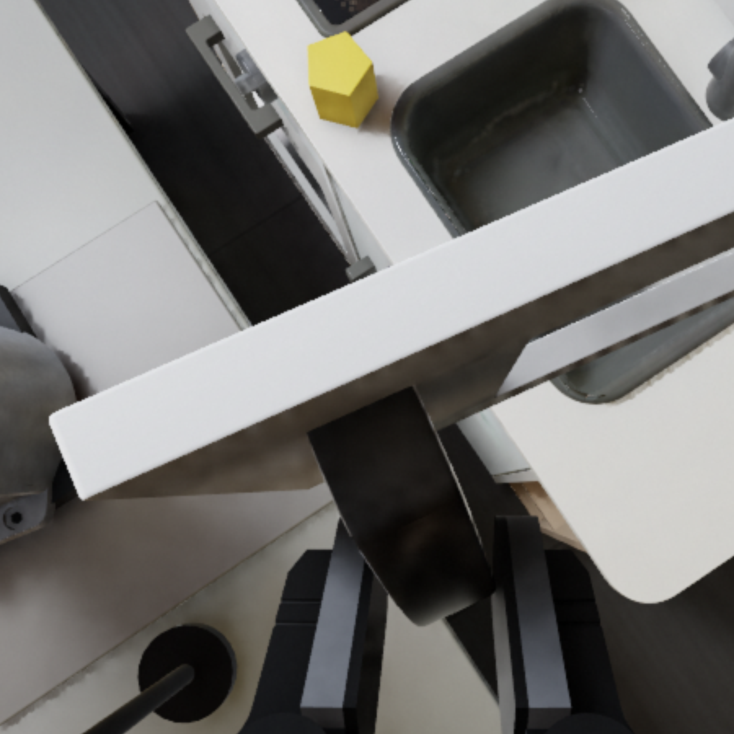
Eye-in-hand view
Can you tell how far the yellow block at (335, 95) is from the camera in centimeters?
around 44.2 centimetres
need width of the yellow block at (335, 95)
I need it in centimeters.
around 4.0 centimetres
